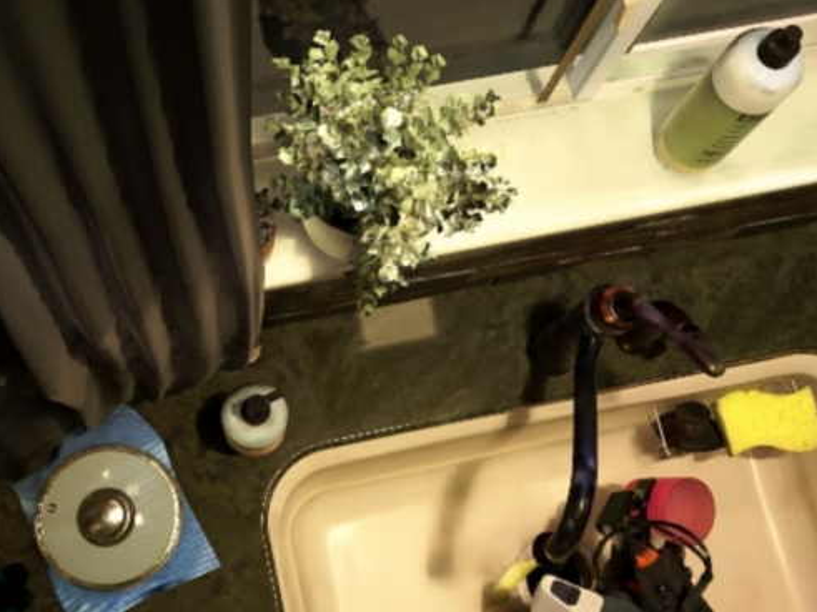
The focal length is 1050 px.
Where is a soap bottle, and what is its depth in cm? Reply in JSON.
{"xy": [693, 143], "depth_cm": 92.5}
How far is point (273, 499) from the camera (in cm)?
117.5
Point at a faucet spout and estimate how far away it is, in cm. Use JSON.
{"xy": [551, 557], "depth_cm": 93.5}
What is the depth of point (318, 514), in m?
1.347
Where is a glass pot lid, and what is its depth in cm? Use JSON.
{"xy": [102, 524], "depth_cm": 107.7}
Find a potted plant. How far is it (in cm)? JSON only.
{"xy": [348, 195], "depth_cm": 77.5}
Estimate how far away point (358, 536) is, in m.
1.352
